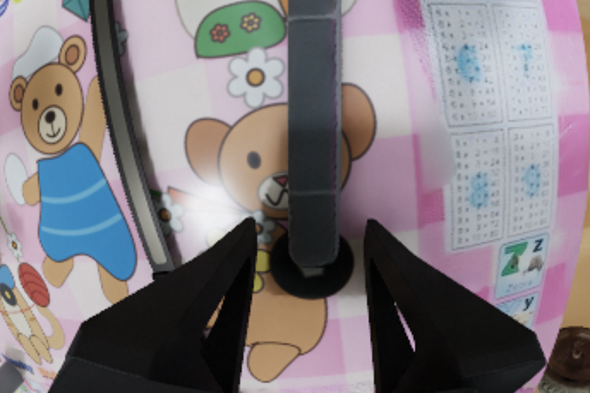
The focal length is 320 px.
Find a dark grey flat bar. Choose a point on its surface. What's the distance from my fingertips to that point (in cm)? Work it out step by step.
Where the fingertips would meet: at (310, 230), depth ~ 11.8 cm
Dark grey flat bar: at (314, 14), depth ~ 10.3 cm
Ahead = object depth - fingertip depth = 10.3 - 11.8 = -1.5 cm
Right of the fingertips ~ 0.1 cm
Down from the fingertips ~ -7.8 cm
Total distance = sqrt(ahead**2 + right**2 + down**2) = sqrt((-1.5)**2 + 0.1**2 + (-7.8)**2) = 7.9 cm
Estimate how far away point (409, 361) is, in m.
0.086
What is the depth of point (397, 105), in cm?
11.4
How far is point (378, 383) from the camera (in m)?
0.085
